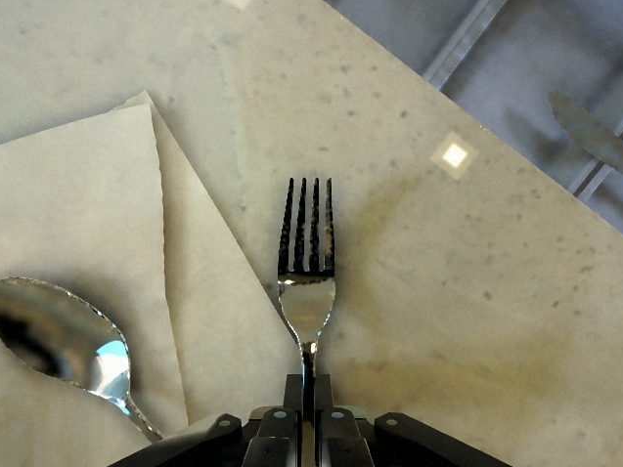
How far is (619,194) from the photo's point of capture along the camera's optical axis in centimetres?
36.6

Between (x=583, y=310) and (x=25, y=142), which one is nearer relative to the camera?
(x=25, y=142)

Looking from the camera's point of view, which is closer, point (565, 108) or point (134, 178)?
point (134, 178)

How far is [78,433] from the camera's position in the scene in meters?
0.211

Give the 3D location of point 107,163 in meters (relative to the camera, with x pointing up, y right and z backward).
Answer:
(0.030, -0.088, -0.197)

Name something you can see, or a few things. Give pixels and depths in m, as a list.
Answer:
- table knife (601, 141): 0.316 m
- silver fork (303, 289): 0.201 m
- silver cutlery (51, 342): 0.204 m

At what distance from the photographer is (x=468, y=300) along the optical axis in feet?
0.696

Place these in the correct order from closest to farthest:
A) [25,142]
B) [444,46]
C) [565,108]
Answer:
1. [25,142]
2. [565,108]
3. [444,46]

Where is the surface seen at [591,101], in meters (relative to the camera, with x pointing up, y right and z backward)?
(0.104, 0.219, -0.361)

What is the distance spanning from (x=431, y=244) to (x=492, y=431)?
0.308ft

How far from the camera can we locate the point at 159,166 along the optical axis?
20.5 cm

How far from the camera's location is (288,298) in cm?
19.9

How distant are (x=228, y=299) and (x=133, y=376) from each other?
57mm

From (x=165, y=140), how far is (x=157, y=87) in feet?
0.078

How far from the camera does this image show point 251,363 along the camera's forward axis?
21.3 cm

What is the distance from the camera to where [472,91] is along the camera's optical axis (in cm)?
36.2

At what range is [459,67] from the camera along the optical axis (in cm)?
35.8

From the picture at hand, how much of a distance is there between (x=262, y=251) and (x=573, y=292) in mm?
144
